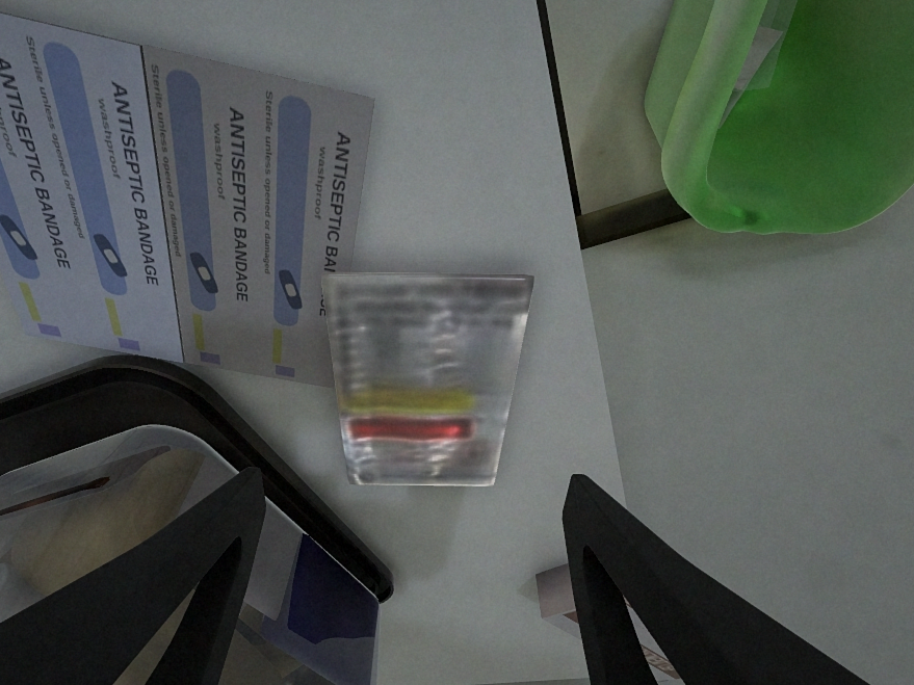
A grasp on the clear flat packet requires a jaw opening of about 5.5 centimeters.
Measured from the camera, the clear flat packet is 14.1 centimeters away.
